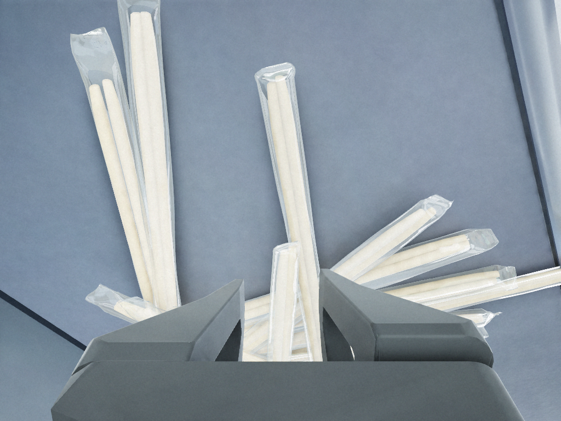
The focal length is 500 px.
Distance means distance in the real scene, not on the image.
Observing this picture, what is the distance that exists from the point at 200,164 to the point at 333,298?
0.125 meters

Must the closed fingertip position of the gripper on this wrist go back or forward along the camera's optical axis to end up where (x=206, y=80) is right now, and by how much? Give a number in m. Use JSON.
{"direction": "forward", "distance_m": 0.039}

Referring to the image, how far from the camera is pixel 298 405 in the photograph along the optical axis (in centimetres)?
7.6

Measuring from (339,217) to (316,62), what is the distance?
0.088 meters

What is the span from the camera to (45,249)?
27.5cm

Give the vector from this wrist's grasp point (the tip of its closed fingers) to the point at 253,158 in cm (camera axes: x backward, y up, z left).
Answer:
(-6.7, 5.0, 1.3)

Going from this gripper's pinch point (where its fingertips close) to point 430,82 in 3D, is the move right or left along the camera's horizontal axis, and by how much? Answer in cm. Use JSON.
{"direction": "right", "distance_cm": 6.0}

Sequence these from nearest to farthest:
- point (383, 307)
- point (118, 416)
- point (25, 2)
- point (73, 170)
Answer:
point (118, 416) → point (383, 307) → point (25, 2) → point (73, 170)

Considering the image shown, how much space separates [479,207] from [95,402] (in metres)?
0.220

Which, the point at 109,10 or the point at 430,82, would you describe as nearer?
the point at 109,10

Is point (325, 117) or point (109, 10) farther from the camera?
point (325, 117)

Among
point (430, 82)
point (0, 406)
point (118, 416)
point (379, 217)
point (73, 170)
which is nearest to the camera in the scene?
point (118, 416)

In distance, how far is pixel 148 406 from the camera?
7.6cm

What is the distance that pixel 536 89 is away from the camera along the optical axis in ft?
0.675

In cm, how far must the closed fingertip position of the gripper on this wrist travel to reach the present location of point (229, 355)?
2.9

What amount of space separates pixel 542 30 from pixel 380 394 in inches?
6.97

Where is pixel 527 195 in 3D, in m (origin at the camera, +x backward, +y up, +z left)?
(-0.246, 0.007, -0.121)

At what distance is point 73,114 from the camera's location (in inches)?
8.41

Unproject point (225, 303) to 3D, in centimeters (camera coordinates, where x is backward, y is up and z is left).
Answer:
(-12.0, -2.2, 1.3)

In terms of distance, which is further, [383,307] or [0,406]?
[0,406]

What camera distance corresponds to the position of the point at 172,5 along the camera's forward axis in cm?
18.1

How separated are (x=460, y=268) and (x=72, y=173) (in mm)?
213

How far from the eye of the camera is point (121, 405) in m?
0.076

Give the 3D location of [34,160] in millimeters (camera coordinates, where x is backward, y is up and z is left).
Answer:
(-231, 23, 113)

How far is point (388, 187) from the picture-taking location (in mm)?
243

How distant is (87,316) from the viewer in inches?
12.62

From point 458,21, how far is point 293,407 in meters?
0.161
